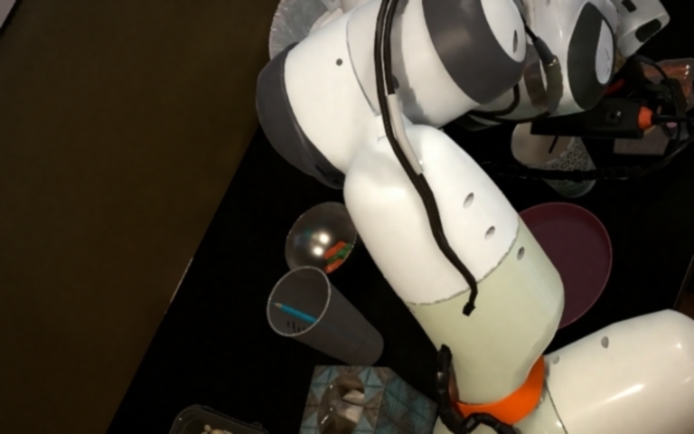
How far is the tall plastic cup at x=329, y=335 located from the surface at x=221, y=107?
Approx. 1.8 ft.

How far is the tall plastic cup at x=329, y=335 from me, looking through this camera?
Approx. 5.2 ft.

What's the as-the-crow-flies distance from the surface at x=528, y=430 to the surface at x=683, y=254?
Approx. 2.1 ft.

